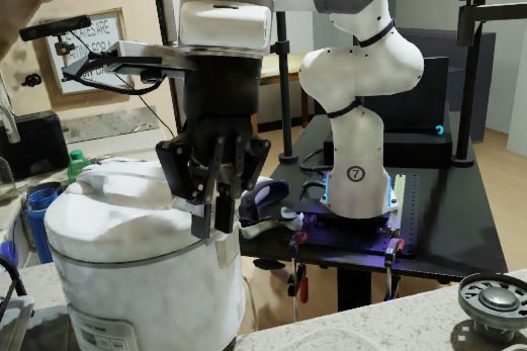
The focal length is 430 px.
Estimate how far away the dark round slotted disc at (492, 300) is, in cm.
59.4
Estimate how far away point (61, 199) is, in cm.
60.1
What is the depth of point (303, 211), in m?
1.085
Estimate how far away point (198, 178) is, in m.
0.427
